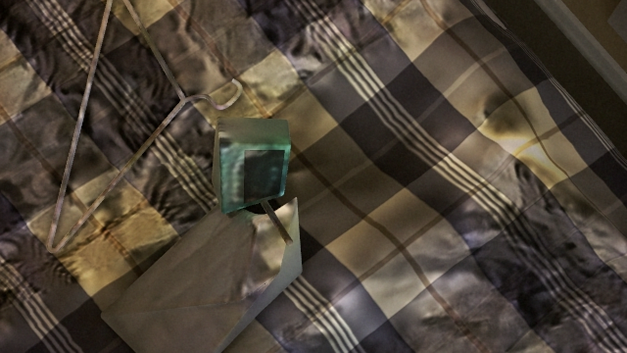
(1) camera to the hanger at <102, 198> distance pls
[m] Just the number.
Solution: 2.18
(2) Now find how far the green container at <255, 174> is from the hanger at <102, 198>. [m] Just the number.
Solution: 0.24
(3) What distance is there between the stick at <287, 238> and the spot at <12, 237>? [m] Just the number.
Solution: 0.44
